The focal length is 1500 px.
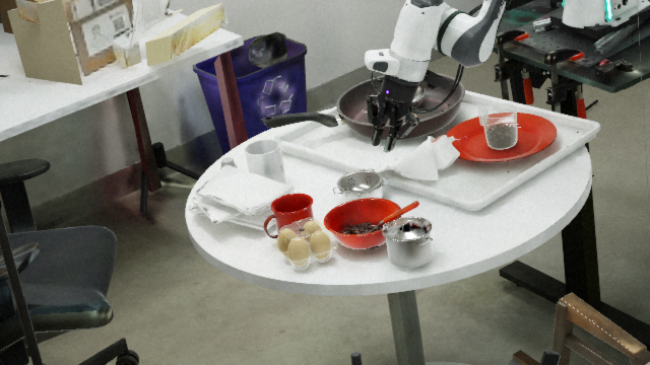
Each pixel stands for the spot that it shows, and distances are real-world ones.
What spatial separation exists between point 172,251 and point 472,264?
1.930 m

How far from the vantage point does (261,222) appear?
126.10 inches

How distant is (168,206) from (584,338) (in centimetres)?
164.9

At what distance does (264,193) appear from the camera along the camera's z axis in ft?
10.644

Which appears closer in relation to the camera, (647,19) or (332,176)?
(332,176)

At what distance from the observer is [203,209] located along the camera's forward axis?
10.590 ft

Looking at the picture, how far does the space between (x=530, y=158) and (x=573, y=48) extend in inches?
17.34

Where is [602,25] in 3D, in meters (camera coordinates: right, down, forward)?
(0.671, -0.379, 3.629)

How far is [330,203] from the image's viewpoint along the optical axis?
3296mm

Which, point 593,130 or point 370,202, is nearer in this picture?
point 370,202

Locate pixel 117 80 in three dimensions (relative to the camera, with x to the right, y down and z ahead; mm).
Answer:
(-569, -280, 4114)

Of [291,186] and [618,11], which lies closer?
[291,186]

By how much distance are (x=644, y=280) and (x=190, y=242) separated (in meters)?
1.448

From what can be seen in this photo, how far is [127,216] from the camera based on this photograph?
501.1 centimetres

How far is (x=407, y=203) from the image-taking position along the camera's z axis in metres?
3.243

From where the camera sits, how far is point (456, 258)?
118.13 inches

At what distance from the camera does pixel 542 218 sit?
3.094 m
